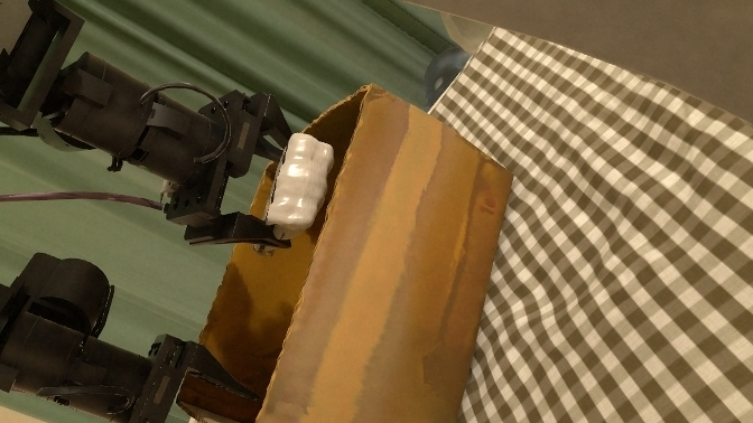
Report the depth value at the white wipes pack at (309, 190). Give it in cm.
About 45.4 centimeters.
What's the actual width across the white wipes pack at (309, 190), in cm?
It's about 4.1 centimeters across.
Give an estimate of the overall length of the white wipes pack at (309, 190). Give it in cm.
Looks like 8.4 centimeters.
